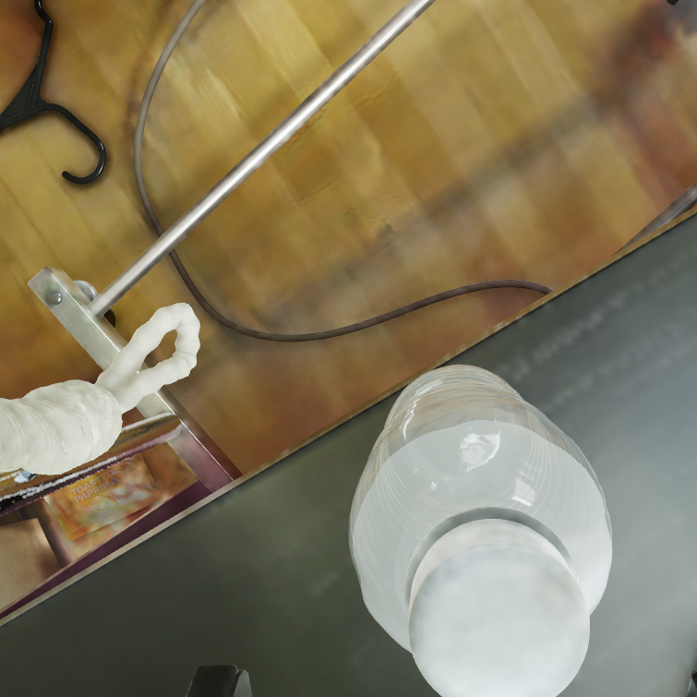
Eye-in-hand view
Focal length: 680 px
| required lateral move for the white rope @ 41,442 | left |
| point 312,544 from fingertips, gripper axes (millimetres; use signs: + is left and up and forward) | [58, -120, 174] |
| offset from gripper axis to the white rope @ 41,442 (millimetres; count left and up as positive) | [73, 21] |
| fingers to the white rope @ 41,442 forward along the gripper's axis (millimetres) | 32 |
